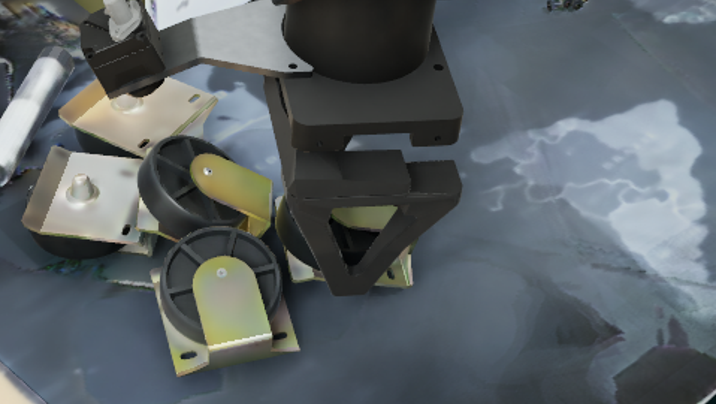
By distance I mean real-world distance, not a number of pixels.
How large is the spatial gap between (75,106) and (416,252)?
6.61 inches

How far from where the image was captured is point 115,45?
0.68 metres

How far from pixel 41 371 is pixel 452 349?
0.550 feet

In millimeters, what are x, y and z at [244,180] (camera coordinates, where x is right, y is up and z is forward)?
(-49, 9, 788)

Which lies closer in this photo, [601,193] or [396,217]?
[396,217]

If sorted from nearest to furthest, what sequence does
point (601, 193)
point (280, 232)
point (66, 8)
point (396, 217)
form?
1. point (396, 217)
2. point (280, 232)
3. point (601, 193)
4. point (66, 8)

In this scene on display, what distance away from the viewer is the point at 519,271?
78.7 centimetres

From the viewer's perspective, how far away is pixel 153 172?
0.77 meters

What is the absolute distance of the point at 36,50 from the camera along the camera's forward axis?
89.3 cm

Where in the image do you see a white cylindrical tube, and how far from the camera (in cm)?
[8,148], 81.5 cm

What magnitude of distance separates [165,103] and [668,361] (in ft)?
0.83

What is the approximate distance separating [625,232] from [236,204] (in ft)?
0.56

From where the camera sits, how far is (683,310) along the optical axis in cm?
77.2

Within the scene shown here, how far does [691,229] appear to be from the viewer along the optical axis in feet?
2.65

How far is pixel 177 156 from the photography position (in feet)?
2.58

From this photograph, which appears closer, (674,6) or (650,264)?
(650,264)

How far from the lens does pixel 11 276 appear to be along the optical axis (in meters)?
0.78

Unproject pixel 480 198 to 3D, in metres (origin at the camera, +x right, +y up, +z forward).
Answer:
(0.055, 0.002, 0.820)
